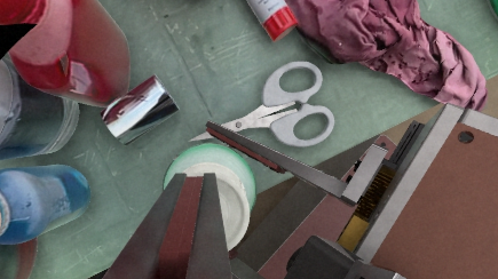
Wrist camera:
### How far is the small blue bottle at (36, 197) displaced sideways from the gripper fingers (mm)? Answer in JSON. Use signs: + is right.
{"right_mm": -115}

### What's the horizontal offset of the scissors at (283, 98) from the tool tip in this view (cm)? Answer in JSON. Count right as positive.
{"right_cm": 6.4}

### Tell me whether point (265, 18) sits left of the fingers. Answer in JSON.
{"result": false}

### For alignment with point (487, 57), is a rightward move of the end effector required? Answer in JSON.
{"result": true}

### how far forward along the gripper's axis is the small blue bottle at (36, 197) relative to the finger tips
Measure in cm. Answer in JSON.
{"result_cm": 10.3}

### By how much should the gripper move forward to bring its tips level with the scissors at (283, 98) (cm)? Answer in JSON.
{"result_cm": 18.7}

